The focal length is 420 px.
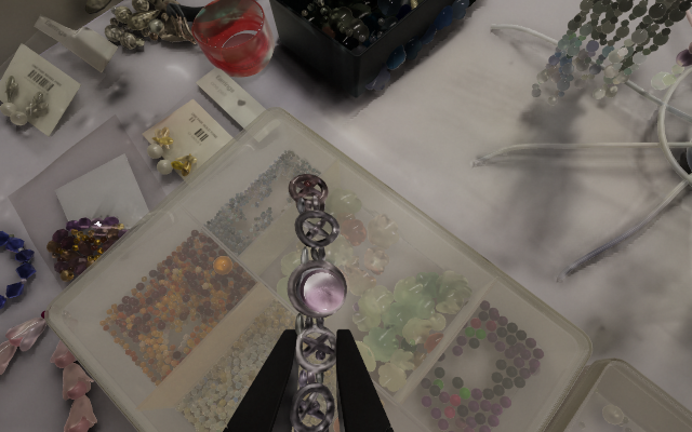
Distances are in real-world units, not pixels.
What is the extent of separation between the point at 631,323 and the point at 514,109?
5.06 inches

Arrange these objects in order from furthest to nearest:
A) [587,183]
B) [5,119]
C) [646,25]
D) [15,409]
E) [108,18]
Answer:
[108,18], [5,119], [587,183], [15,409], [646,25]

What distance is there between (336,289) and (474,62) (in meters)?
0.195

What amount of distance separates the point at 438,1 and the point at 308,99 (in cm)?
9.4

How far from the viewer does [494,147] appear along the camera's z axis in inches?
9.29

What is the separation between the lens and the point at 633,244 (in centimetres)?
21.3

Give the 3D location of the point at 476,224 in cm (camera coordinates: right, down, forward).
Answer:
(6.8, 0.4, 21.9)

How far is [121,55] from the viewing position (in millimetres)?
267

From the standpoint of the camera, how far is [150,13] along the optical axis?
268 millimetres

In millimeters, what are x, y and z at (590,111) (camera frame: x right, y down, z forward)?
(143, -61, 244)

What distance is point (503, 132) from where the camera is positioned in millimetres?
240

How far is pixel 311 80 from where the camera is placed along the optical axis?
257 mm

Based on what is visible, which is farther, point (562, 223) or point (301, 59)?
point (301, 59)

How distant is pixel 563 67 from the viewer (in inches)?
8.21

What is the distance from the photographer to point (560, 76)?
0.706 ft

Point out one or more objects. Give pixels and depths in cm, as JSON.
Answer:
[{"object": "red clear cup", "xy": [233, 15], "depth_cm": 26.1}, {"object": "jewellery stand", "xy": [678, 9], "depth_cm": 15.3}, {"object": "black cord necklace", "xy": [176, 27], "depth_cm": 26.2}]

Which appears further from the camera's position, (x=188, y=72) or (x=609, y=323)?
(x=188, y=72)

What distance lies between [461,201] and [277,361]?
0.474ft
